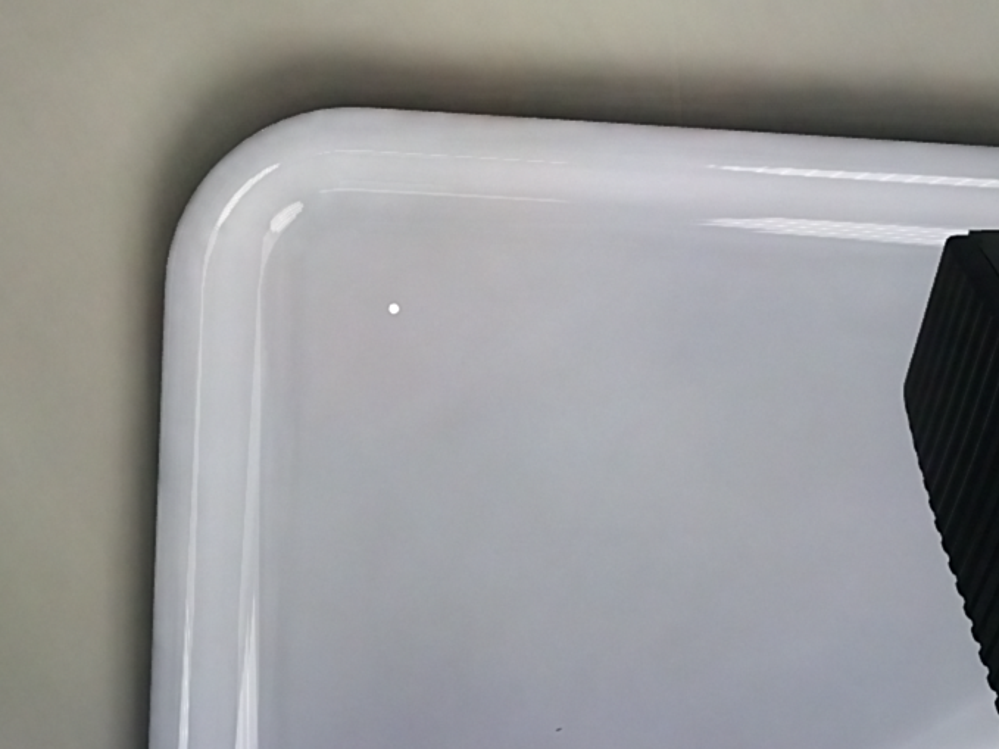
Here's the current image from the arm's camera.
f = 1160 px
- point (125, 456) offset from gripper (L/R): Left: 6.6 centimeters
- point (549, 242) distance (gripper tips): 10.5 centimeters
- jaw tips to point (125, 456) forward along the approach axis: 6.0 centimeters
